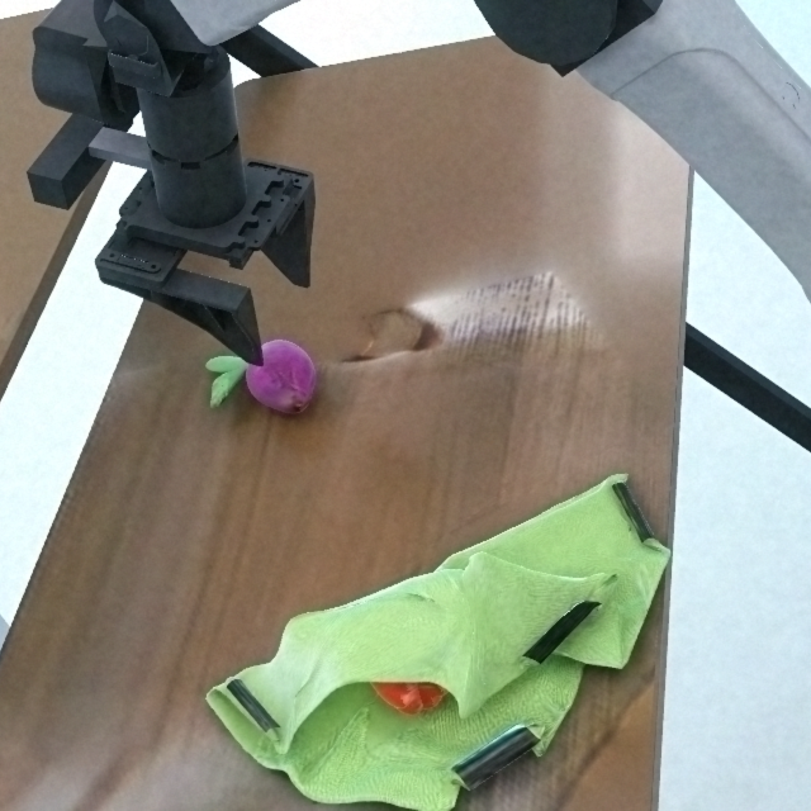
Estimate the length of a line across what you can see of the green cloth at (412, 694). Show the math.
Actual size ≈ 24.8 cm
Edges: (259, 763), (657, 586)
Apparent size = sqrt((657 - 259)^2 + (763 - 586)^2) = 436 px
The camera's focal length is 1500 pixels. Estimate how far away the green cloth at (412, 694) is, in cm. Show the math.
Depth = focal length * actual size / apparent size = 1500 * 24.8 / 436 = 85.3 cm
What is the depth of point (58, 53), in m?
0.897
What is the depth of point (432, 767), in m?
0.821
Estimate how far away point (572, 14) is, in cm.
66.1
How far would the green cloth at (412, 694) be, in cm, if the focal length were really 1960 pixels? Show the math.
Depth = focal length * actual size / apparent size = 1960 * 24.8 / 436 = 111.5 cm
